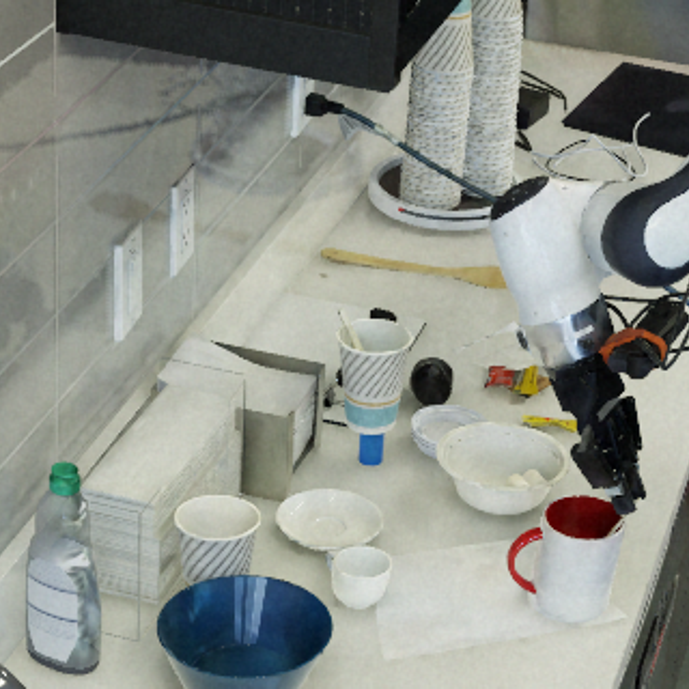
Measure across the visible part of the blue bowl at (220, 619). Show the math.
Physical span ≈ 17.2 cm
Opposite edges: (157, 631), (331, 631)
Apparent span = 331 - 157 = 174 px
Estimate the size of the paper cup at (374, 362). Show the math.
Physical span ≈ 13.5 cm
Opposite edges: (374, 318), (374, 434)
Apparent span = 434 - 318 = 116 px
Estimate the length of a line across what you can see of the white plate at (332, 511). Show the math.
Physical span ≈ 11.9 cm
Opposite edges: (276, 519), (383, 519)
Apparent span = 383 - 276 = 107 px
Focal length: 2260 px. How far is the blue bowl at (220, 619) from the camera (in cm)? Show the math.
Distance from the camera = focal length × physical span / apparent span = 2260 × 17.2 / 174 = 223.4 cm
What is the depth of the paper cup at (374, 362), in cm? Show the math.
Distance from the camera = focal length × physical span / apparent span = 2260 × 13.5 / 116 = 263.0 cm
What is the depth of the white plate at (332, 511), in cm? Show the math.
Distance from the camera = focal length × physical span / apparent span = 2260 × 11.9 / 107 = 251.3 cm
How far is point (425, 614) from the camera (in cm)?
239.7
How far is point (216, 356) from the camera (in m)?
2.633
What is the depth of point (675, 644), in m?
3.398
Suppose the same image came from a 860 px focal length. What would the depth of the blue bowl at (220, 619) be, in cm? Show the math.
Distance from the camera = focal length × physical span / apparent span = 860 × 17.2 / 174 = 85.0 cm
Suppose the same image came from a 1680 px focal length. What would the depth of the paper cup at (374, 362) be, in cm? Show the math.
Distance from the camera = focal length × physical span / apparent span = 1680 × 13.5 / 116 = 195.5 cm
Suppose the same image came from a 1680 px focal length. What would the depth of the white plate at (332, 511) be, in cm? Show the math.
Distance from the camera = focal length × physical span / apparent span = 1680 × 11.9 / 107 = 186.8 cm
